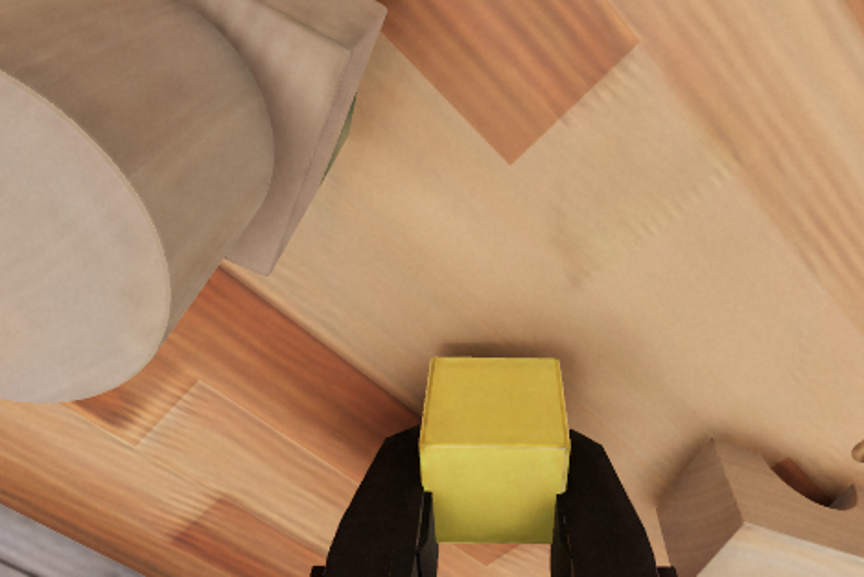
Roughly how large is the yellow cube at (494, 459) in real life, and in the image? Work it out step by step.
True size ≈ 4.0 cm
Opposite edges: (494, 358), (494, 543)
Size in pixels = 543 − 358 = 185 px
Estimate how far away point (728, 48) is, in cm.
12.1
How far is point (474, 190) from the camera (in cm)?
13.7
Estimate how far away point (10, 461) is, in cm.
18.1
